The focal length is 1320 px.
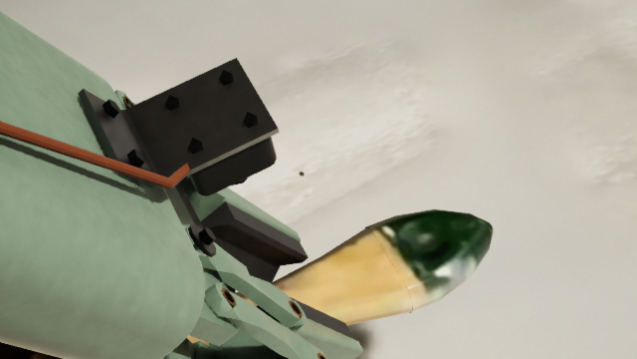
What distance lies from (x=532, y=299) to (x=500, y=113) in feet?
0.42

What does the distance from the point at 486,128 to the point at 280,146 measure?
0.11m

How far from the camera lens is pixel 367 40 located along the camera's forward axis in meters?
0.74

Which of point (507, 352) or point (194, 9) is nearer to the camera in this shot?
point (507, 352)

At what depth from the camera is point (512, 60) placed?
0.73 m

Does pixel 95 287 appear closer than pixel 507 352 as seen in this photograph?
Yes

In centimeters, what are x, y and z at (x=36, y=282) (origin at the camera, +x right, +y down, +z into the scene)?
(-6.1, 2.2, 28.9)

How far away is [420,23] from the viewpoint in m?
0.75

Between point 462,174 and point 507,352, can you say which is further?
point 462,174

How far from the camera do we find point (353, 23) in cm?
75.3

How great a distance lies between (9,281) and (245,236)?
0.16 m

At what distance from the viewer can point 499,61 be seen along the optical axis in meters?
0.73

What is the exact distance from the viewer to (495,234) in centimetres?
63.6

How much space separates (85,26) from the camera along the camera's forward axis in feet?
2.48

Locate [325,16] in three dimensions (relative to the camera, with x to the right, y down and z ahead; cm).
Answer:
(0.4, -9.3, 75.8)

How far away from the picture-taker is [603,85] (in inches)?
28.02

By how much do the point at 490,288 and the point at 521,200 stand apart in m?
0.06
